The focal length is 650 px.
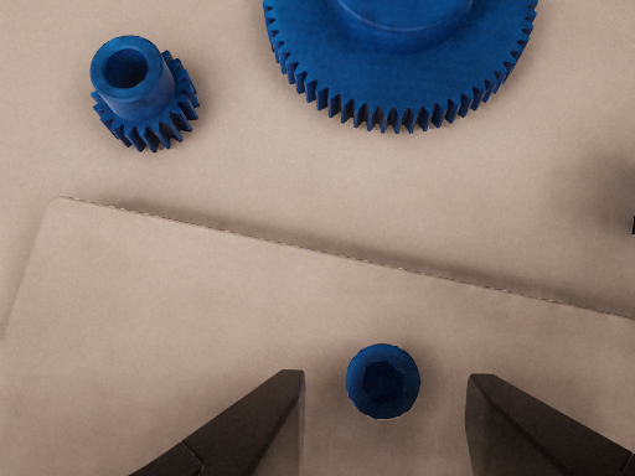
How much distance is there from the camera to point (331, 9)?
0.472 ft

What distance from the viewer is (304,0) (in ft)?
0.486

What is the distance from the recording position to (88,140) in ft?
0.502

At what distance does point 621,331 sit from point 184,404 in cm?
8.6

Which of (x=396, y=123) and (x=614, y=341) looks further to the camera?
(x=396, y=123)

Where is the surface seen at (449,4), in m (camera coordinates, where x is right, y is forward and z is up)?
(0.027, 0.135, 0.048)

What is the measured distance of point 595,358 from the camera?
0.125 metres

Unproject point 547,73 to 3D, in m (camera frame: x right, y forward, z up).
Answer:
(0.054, 0.153, 0.039)

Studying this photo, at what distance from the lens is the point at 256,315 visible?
0.422ft

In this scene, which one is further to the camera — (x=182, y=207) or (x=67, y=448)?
(x=182, y=207)

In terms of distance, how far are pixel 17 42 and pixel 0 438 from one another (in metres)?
0.094

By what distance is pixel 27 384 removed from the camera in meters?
0.127

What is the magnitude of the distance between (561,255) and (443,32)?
55 mm

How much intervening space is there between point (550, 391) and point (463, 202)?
4.5 centimetres

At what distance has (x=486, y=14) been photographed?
14.6 centimetres

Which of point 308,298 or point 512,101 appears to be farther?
point 512,101

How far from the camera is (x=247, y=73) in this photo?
0.155m
